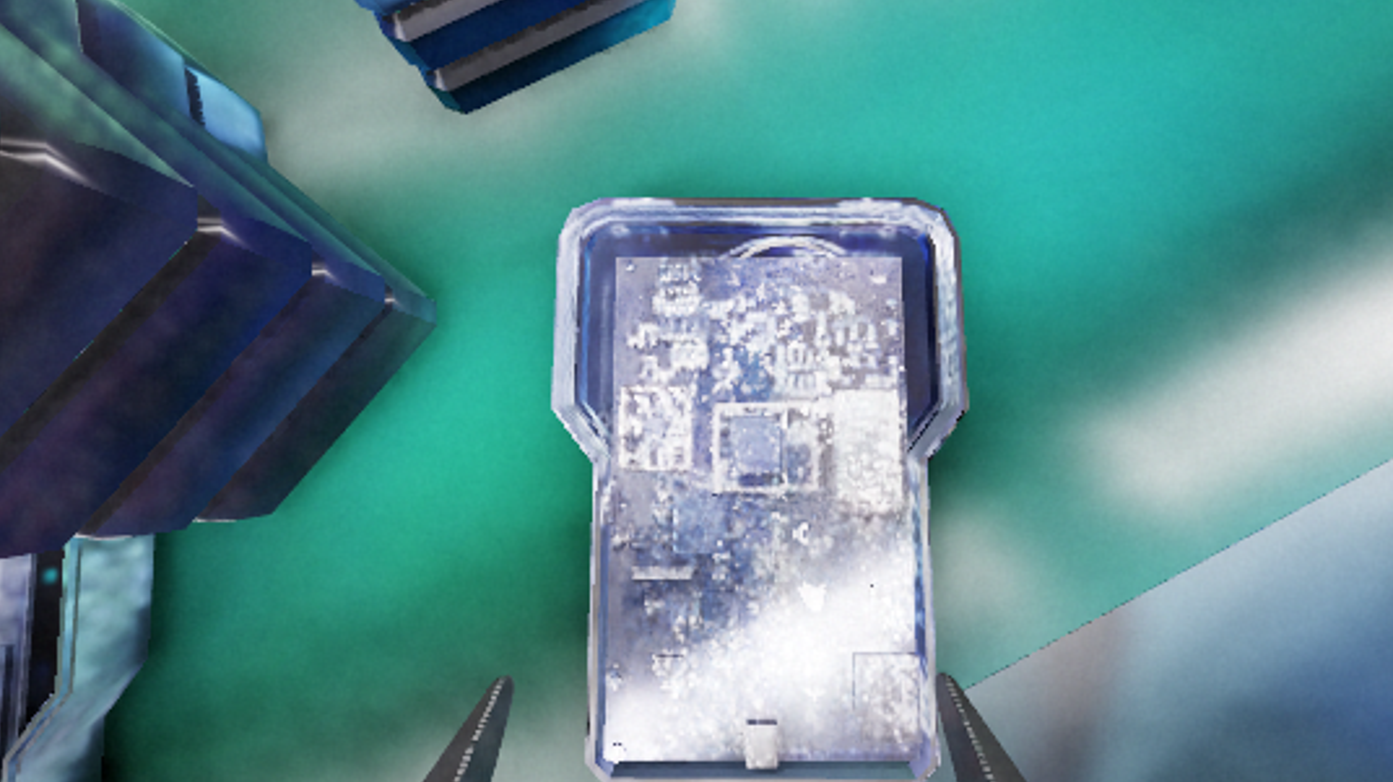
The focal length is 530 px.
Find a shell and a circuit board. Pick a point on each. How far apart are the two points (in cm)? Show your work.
Shell: pixel (474, 24), depth ≈ 13.9 cm
Circuit board: pixel (843, 359), depth ≈ 13.8 cm
Offset across the image ≈ 13.1 cm
Depth offset = 13.9 − 13.8 = 0.1 cm
Distance = √(offset across the image² + depth offset²) = √(13.1² + 0.1²) = 13.1 cm
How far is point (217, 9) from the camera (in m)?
0.173
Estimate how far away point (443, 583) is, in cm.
15.2
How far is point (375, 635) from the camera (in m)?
0.150
